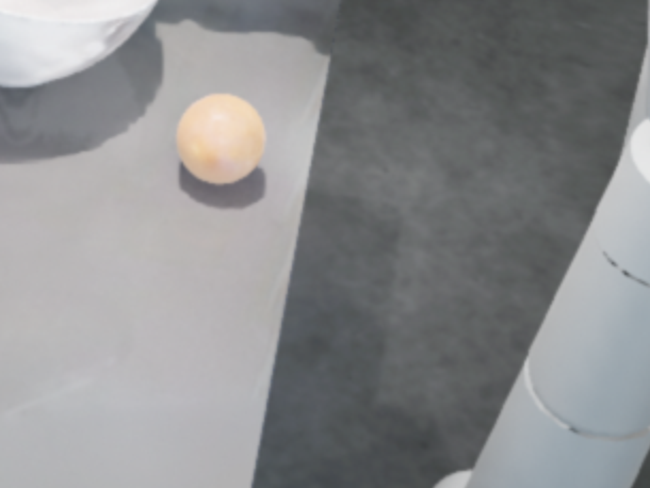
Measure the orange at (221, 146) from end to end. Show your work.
Actual size ≈ 8.4 cm
Endpoints: (221, 93), (221, 182)
Apparent size = 182 - 93 = 89 px
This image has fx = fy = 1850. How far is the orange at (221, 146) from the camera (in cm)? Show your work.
Distance from the camera = focal length × actual size / apparent size = 1850 × 8.4 / 89 = 174.6 cm
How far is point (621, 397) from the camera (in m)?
1.858
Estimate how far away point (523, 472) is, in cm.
199.3
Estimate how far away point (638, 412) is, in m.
1.880
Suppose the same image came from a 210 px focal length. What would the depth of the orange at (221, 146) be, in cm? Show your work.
Distance from the camera = focal length × actual size / apparent size = 210 × 8.4 / 89 = 19.8 cm
